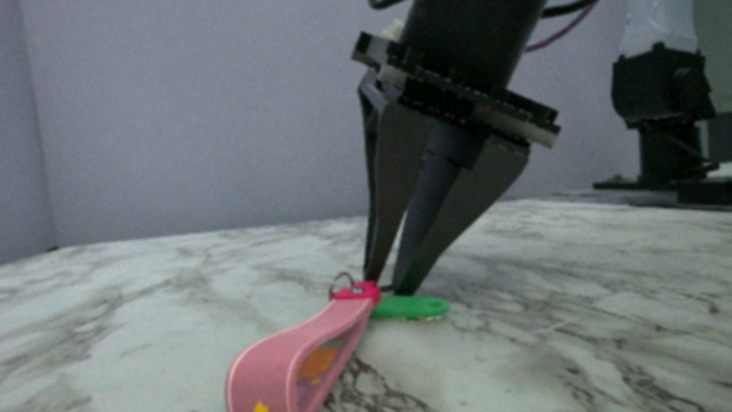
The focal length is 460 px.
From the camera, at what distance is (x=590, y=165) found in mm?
859

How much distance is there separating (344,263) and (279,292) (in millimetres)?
76

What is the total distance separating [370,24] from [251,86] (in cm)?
22.6

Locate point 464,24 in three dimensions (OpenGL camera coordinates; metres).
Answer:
(0.041, 0.075, -0.188)

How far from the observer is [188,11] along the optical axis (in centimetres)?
72.4

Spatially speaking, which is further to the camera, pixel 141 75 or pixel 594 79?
pixel 594 79

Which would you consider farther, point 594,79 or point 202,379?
point 594,79

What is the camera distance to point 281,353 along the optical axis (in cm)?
11.2

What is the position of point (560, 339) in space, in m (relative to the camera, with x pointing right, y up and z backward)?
(0.065, -0.045, -0.151)

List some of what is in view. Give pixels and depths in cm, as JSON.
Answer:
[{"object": "pink keyring", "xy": [257, 379], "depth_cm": 10.6}, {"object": "green key tag", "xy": [411, 314], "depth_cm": 18.0}]

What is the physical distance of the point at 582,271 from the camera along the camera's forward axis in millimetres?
239

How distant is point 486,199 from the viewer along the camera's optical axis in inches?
7.55

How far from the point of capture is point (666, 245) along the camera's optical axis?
28.8cm

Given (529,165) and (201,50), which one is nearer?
(201,50)

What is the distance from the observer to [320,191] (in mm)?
767

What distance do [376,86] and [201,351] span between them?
0.459 feet

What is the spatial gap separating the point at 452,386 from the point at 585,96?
2.828 feet

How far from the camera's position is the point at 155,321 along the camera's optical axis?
0.219 meters
